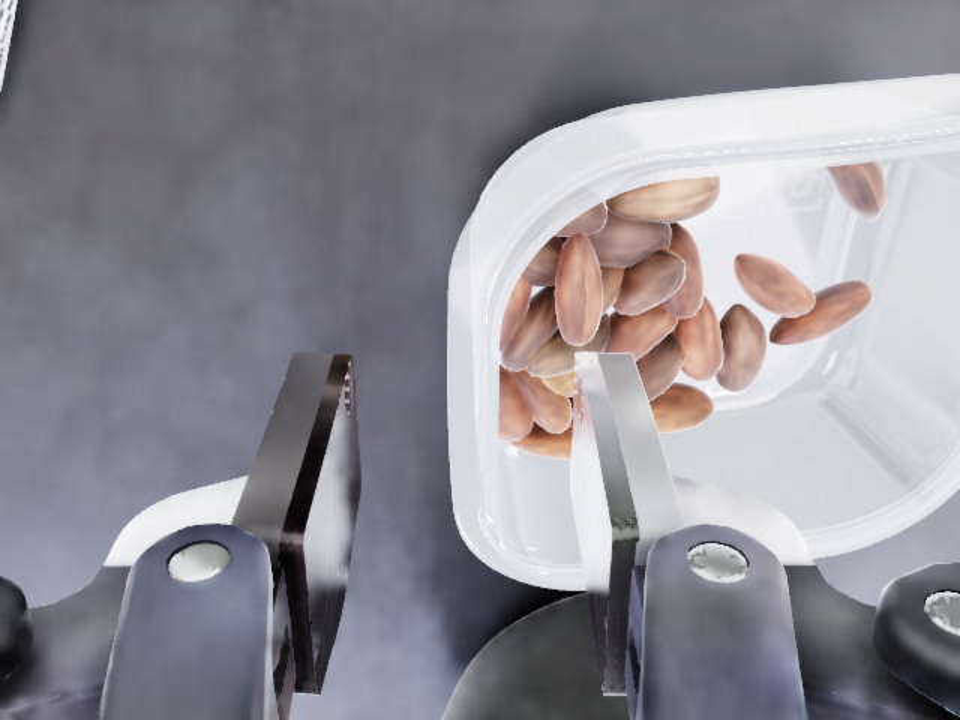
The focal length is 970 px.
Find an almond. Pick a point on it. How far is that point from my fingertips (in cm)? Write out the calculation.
Where the fingertips would meet: pixel (465, 417), depth ≈ 12.8 cm
Almond: pixel (857, 296), depth ≈ 16.5 cm
Forward = object depth - fingertip depth = 16.5 - 12.8 = 3.7 cm
Right of the fingertips ≈ 6.6 cm
Down from the fingertips ≈ -1.9 cm
Total distance = sqrt(forward^2 + right^2 + down^2) = sqrt(3.7^2 + 6.6^2 + (-1.9)^2) = 7.8 cm
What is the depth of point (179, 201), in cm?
14.6
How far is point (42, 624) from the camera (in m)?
0.08
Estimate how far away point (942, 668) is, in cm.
7.3
